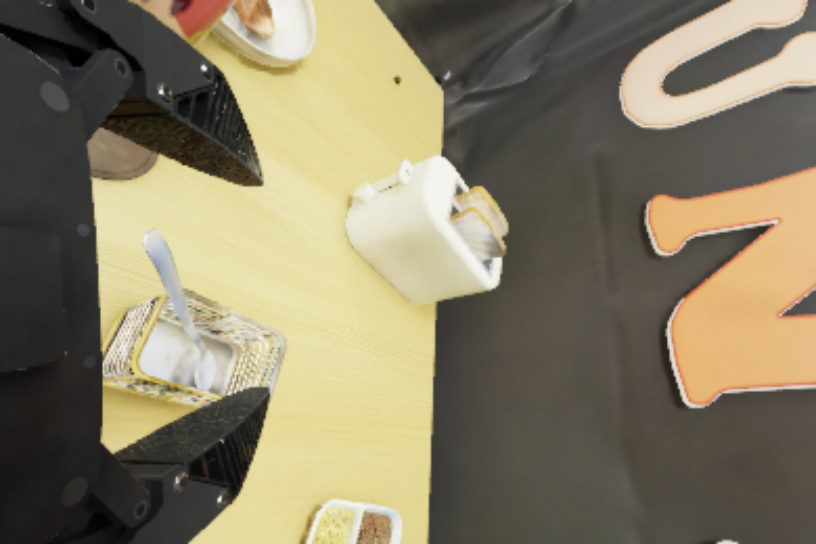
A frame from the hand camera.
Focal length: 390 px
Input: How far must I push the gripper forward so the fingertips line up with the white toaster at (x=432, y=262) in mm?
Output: 404 mm more.
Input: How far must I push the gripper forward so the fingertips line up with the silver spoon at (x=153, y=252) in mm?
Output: 49 mm more.
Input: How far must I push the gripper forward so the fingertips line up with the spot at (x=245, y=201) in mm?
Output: 266 mm more.
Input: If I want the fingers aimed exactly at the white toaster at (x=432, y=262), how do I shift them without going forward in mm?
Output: 55 mm right and 31 mm up to line up with the white toaster at (x=432, y=262).
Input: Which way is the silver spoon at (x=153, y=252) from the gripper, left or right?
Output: Hmm, left.
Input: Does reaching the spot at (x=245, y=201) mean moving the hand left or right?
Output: Left, I think.
